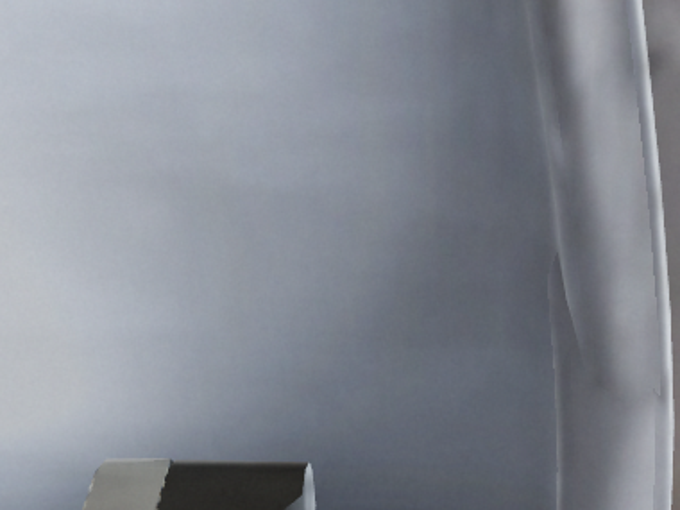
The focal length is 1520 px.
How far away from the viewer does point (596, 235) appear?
9.7 cm

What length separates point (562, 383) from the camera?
0.10 meters

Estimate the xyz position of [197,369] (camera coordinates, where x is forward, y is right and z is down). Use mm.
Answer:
(120, -11, 9)

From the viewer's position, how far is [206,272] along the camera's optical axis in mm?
113

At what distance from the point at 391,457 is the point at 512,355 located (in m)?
0.02

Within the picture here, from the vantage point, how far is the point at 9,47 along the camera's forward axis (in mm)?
102

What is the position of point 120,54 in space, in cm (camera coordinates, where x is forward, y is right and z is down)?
(10.2, -1.4, -1.3)

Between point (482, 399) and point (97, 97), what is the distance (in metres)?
0.04

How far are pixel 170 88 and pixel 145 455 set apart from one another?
0.04 m

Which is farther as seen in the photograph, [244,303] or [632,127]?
[244,303]

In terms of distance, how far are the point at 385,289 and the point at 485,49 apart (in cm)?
2.2

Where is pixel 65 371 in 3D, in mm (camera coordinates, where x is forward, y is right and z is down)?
(122, -21, 9)

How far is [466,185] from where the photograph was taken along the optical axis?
0.10 m

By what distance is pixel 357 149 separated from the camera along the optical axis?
10.4 centimetres

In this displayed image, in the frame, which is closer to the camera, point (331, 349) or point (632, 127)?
point (632, 127)

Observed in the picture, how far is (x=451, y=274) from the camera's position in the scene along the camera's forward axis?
11.0 cm

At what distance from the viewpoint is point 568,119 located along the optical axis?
0.306ft

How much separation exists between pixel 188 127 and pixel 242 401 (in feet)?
0.09

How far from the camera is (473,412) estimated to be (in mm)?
120

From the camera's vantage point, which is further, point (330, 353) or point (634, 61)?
point (330, 353)

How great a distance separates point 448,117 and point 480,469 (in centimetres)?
3.6
